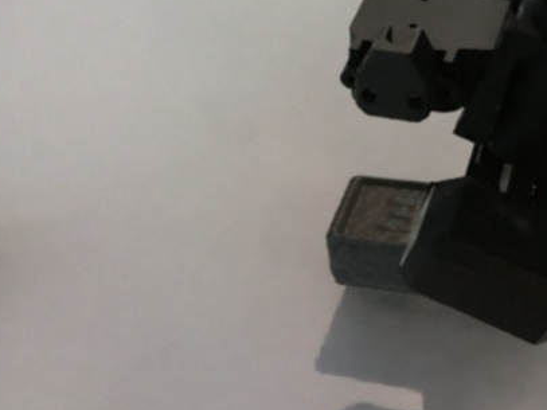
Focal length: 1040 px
Input: Depth of the spot at (67, 133) from the viewer in cm? Roughly is fine.
Output: 66 cm
Input: What's the range from the camera to the spot at (339, 377) in cm? Roughly is fine.
Output: 48 cm
Input: Is the spot at (367, 163) less than 100 cm out from the lens?
Output: yes
Input: Tell me how far it is between the spot at (227, 213) and the spot at (504, 65). [cm] Roughly is fine.
Output: 23 cm
